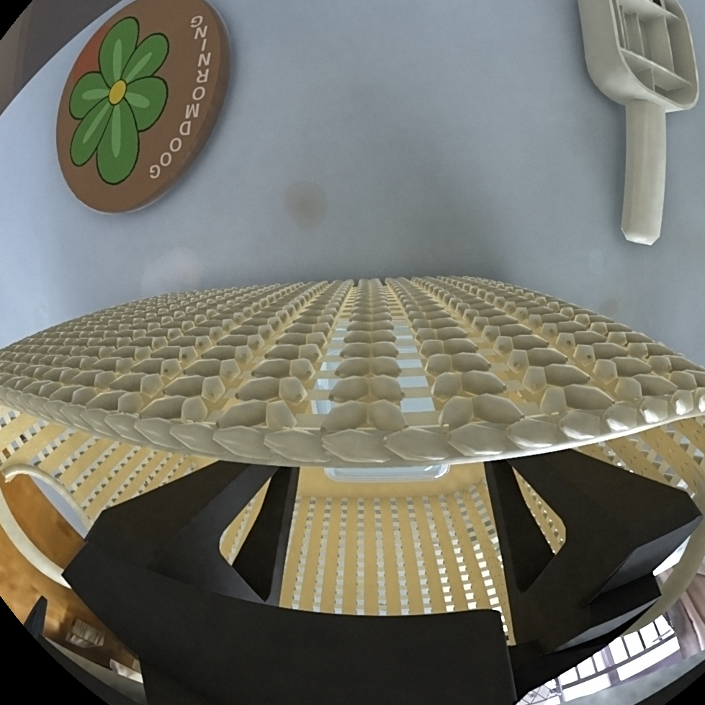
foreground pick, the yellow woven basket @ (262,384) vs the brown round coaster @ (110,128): The yellow woven basket
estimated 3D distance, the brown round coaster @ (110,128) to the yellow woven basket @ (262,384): 0.13 metres
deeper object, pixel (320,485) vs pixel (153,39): Pixel (320,485)
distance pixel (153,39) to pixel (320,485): 0.22 metres
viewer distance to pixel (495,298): 0.06 metres
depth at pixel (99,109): 0.08 metres
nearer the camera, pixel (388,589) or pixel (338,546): Pixel (388,589)
